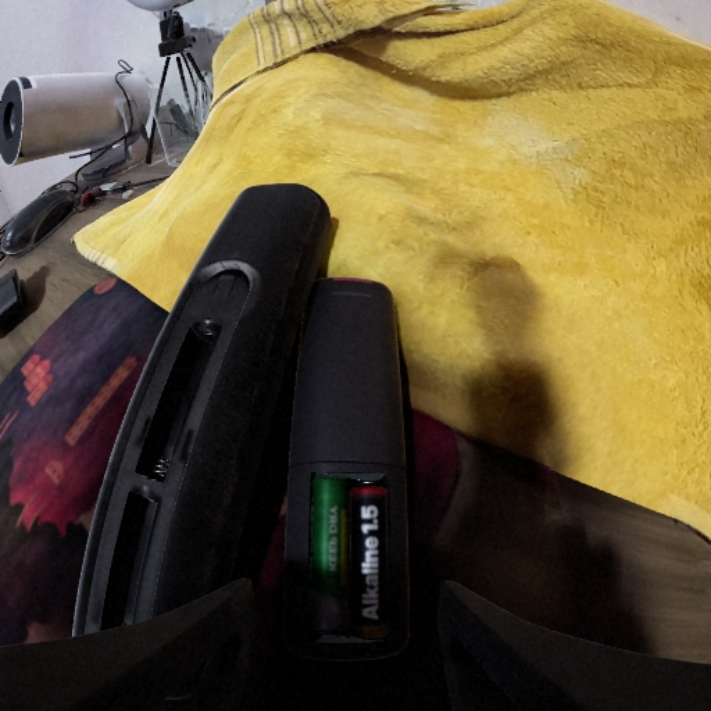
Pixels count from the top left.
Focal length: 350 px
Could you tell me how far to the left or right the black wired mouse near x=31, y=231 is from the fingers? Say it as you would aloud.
thirty-one centimetres left

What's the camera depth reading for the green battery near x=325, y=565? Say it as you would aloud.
eight centimetres

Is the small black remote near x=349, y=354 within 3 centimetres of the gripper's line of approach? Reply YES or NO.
NO

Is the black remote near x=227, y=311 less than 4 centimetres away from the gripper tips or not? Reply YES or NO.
NO

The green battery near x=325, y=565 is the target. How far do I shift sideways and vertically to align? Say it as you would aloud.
one centimetre left / one centimetre up

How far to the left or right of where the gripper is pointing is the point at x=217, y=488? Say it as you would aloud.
three centimetres left

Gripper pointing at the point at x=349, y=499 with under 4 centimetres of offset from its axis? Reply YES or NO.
YES

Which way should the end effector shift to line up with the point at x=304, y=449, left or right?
left

